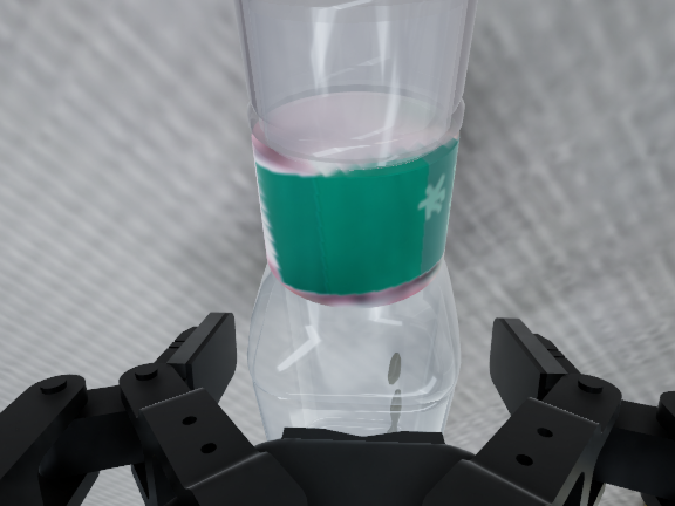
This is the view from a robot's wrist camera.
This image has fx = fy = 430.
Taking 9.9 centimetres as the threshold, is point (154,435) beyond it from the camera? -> nope
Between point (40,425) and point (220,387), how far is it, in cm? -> about 5.4 centimetres
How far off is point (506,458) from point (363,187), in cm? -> about 4.9 centimetres
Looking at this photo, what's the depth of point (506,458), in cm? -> about 6.8 centimetres
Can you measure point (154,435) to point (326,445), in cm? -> about 3.0 centimetres
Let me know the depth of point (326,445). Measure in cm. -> about 8.0 centimetres
